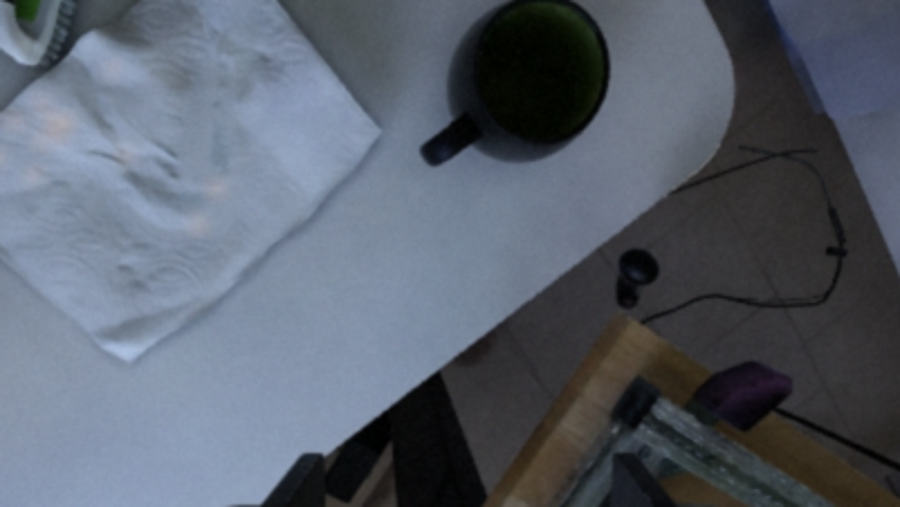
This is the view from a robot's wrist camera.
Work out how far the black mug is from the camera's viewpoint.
The depth is 44.0 centimeters.
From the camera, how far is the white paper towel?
41.1 centimeters from the camera.
